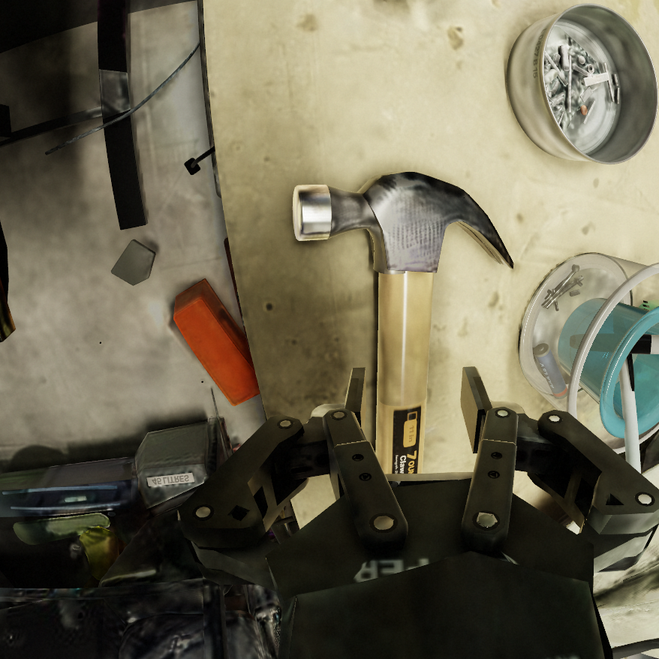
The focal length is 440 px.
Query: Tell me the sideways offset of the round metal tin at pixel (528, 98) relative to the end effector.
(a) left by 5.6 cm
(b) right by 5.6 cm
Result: b
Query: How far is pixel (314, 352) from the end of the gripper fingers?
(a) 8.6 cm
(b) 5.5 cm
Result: b
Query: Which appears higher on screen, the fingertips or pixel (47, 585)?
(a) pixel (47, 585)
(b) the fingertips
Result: b
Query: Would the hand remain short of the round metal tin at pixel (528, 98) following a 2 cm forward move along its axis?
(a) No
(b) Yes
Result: b
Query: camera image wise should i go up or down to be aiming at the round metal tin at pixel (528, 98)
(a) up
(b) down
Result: a
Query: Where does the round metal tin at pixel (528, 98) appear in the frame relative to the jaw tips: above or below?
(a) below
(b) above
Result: b
